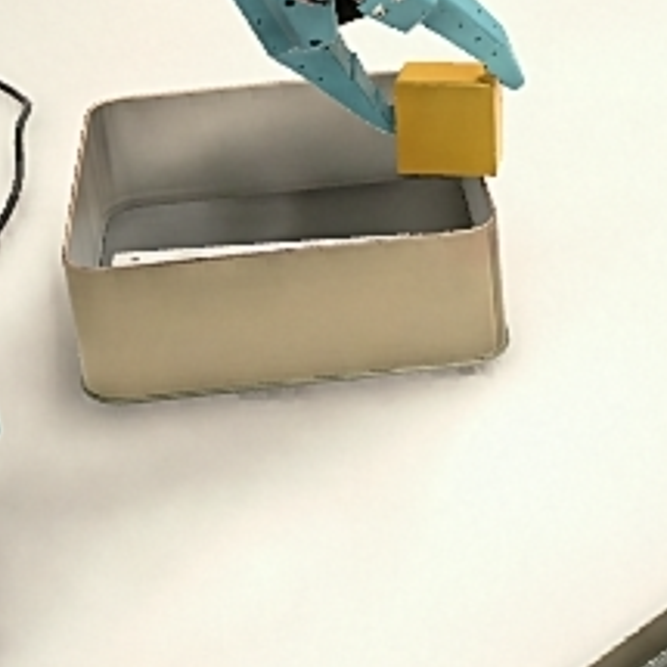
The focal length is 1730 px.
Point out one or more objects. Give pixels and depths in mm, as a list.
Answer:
- deep metal bin (153, 196): 838 mm
- yellow block (454, 116): 675 mm

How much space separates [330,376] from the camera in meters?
0.69

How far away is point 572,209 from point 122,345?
0.24 m

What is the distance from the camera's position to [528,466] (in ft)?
2.07

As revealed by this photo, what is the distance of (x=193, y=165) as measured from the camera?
83.1cm

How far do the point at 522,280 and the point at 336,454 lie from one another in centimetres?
14.5

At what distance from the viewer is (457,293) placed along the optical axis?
67.5 centimetres

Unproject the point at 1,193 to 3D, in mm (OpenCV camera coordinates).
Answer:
(-164, -70, 874)

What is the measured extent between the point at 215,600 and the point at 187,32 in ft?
1.77

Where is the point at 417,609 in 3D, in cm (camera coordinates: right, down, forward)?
(2.8, 9.0, 57.0)

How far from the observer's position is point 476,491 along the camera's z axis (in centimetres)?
62.1

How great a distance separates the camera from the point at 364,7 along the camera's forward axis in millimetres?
621

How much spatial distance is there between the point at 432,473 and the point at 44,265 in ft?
0.83

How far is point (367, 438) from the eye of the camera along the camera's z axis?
657mm

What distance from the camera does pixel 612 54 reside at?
3.157 feet
